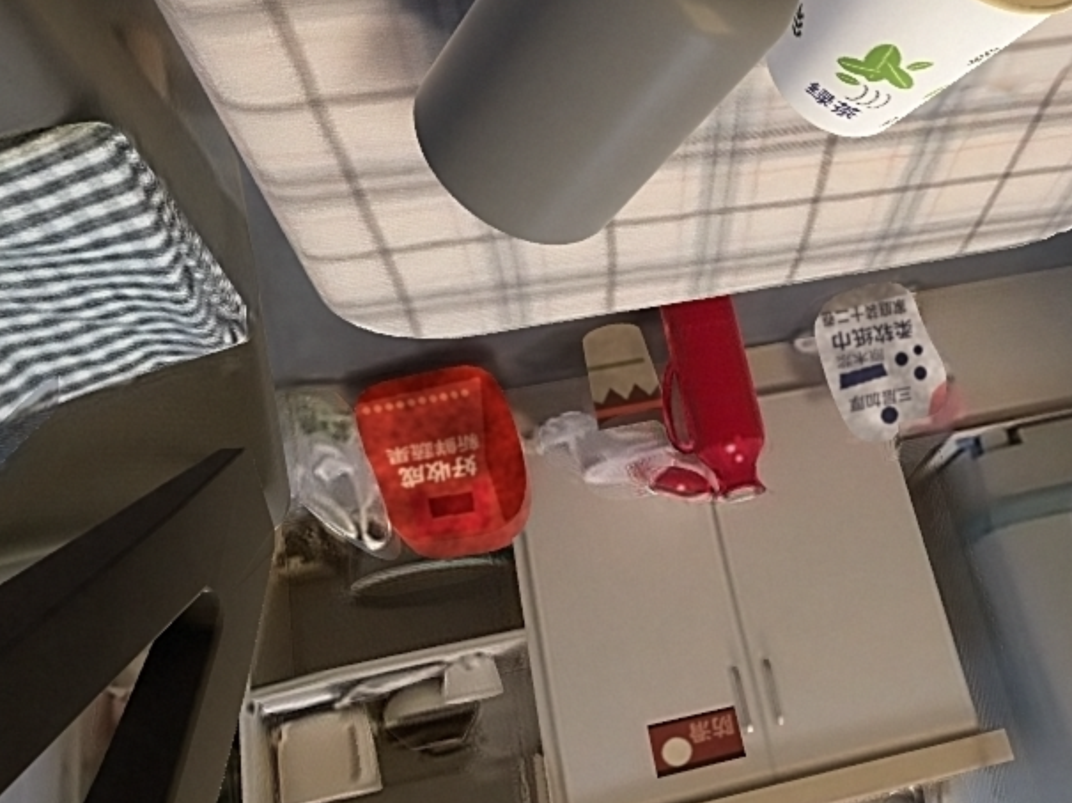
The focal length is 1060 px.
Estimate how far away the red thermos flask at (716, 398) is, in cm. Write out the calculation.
Real size ≈ 15.0 cm
Edge pixels: (662, 412), (754, 389)
Size in the image = sqrt((754 - 662)^2 + (412 - 389)^2) = 95 px
Depth = focal length * real size / size in the image = 1060 * 15.0 / 95 = 167.4 cm
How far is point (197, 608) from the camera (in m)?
0.10
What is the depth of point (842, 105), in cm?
32.2
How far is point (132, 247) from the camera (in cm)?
73.1
